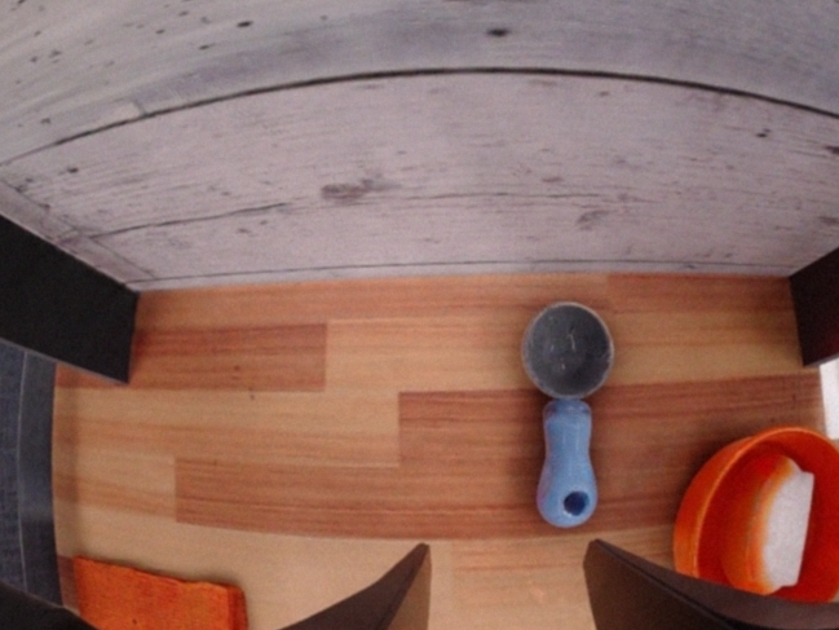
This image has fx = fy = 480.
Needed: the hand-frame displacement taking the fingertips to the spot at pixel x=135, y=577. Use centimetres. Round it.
17 left, 7 down, 2 forward
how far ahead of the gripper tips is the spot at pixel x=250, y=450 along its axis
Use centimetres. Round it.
7
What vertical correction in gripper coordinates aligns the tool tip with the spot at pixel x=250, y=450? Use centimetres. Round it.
3 down
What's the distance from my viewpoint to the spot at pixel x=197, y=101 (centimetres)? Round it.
8
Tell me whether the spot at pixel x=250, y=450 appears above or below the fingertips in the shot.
above
